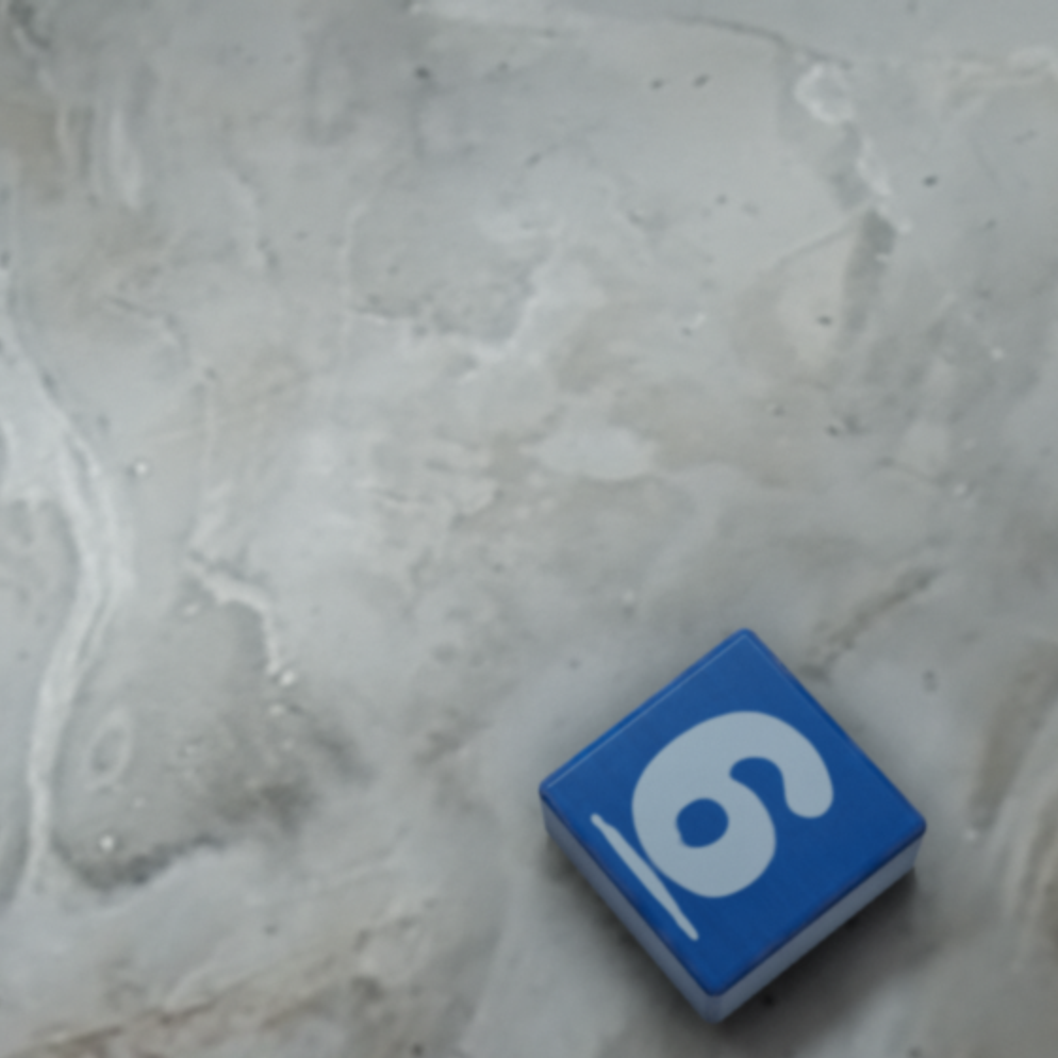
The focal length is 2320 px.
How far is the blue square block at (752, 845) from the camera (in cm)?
22.7
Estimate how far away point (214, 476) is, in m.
0.268
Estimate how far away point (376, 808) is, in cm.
25.0
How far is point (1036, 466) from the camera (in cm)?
25.5
